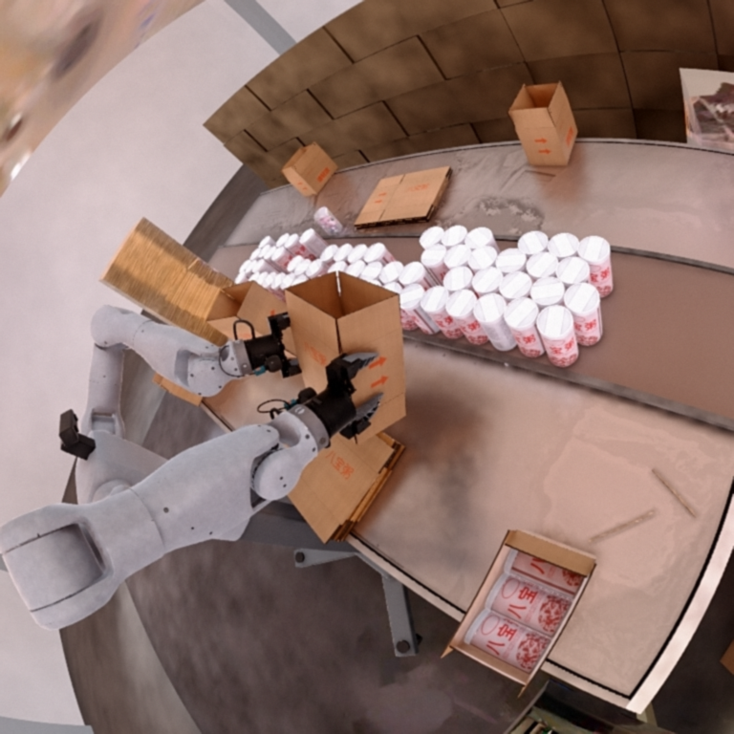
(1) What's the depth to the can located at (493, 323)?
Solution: approximately 25.7 inches
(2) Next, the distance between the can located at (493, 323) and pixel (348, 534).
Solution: approximately 21.9 inches
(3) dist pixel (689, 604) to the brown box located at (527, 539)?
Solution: approximately 13.7 inches
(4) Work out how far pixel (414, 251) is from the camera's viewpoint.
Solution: approximately 41.1 inches
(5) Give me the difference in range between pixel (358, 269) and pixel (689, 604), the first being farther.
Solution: approximately 24.7 inches
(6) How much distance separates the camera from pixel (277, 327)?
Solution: approximately 28.6 inches
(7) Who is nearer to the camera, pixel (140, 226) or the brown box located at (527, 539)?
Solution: the brown box located at (527, 539)
